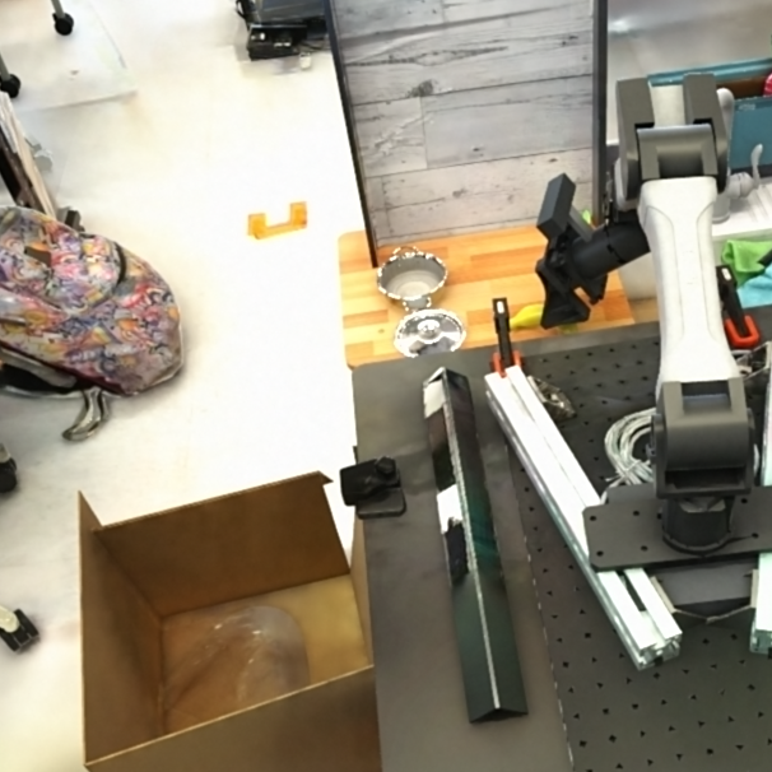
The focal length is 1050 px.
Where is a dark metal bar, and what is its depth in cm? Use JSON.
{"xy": [452, 401], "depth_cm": 113.9}
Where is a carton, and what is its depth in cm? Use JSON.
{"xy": [226, 745], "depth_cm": 136.2}
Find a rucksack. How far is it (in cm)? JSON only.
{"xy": [108, 291], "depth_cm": 224.5}
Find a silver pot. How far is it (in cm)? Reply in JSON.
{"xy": [422, 274], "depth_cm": 152.0}
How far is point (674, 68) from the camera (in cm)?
287.6
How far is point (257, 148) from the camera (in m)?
2.803
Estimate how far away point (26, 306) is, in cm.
205.1
